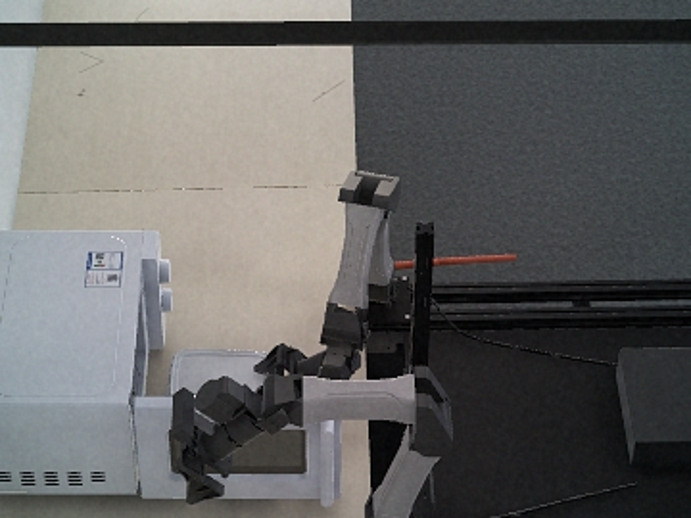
Along the viewing direction, how far away is the white microwave at pixel (64,426)? Reply in plain English.
Approximately 12 feet.
Along the viewing direction, how far away is the dark grey box at pixel (682,396)? Reply in plain English.
Approximately 13 feet.
Along the viewing direction, how far away is point (121,282)? Reply in plain English.
Approximately 12 feet.
Along the viewing direction, how far away is point (25,177)? Reply in plain English.
Approximately 14 feet.
Along the viewing direction, how far away is point (620,240)? Reply in plain English.
Approximately 17 feet.
Along the viewing direction, how far away is point (417,96)? Reply in plain English.
Approximately 19 feet.
